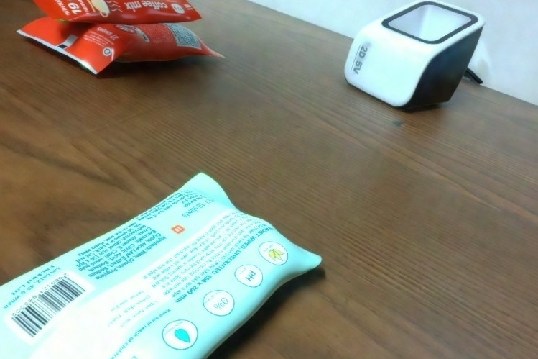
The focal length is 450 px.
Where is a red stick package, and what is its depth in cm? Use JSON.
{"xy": [74, 11], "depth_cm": 35.8}
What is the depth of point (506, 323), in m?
0.217
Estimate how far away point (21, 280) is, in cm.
15.7
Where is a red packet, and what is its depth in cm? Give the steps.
Pixel: (162, 45)
Endpoints: (42, 43), (216, 52)
Size in the image = sqrt((216 - 42)^2 + (52 - 43)^2) = 174 px
True size: about 15.1 cm
Distance from the camera = focal length * true size / size in the image = 450 * 15.1 / 174 = 39.1 cm
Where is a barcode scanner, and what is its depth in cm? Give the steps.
Pixel: (430, 37)
Endpoints: (362, 28), (464, 72)
Size in the image = sqrt((464 - 362)^2 + (72 - 28)^2) = 111 px
True size: about 11.6 cm
Distance from the camera = focal length * true size / size in the image = 450 * 11.6 / 111 = 47.0 cm
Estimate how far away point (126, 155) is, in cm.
27.1
